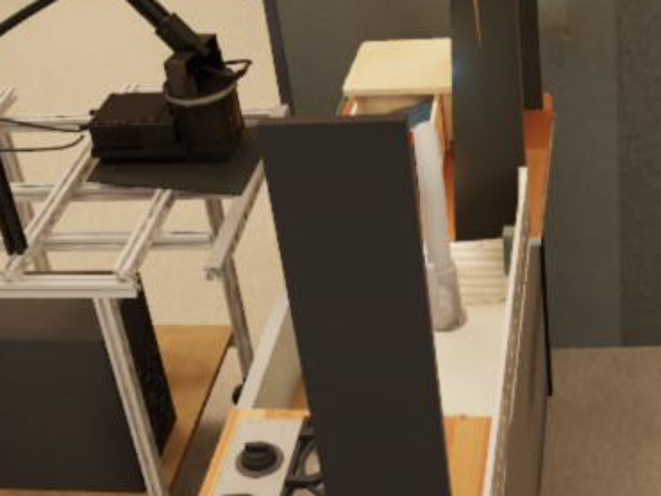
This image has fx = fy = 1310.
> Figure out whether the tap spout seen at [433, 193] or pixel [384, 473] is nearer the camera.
Pixel [384, 473].
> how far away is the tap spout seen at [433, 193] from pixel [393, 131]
Approximately 0.6 metres.
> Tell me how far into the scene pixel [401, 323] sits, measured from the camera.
Approximately 0.9 metres.
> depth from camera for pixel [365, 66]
Approximately 1.8 metres.
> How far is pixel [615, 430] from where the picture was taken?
Approximately 2.1 metres.
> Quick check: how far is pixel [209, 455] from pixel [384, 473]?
Approximately 1.2 metres.
